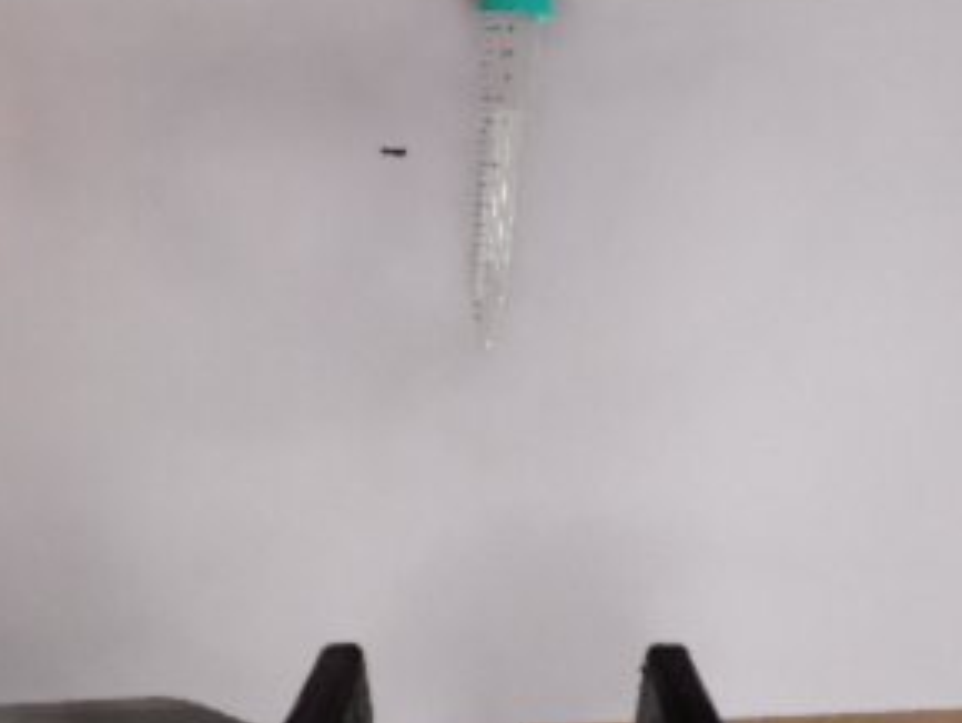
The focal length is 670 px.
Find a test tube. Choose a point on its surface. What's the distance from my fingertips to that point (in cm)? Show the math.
Where the fingertips would meet: at (504, 678), depth ≈ 11.5 cm
Test tube: at (500, 84), depth ≈ 19.9 cm
Ahead = object depth - fingertip depth = 19.9 - 11.5 = 8.4 cm
Right of the fingertips ≈ -0.2 cm
Down from the fingertips ≈ -13.9 cm
Distance = √(ahead² + right² + down²) = √(8.4² + (-0.2)² + (-13.9)²) = 16.2 cm
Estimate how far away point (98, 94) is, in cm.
21.9
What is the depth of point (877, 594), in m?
0.279
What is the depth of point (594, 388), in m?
0.250
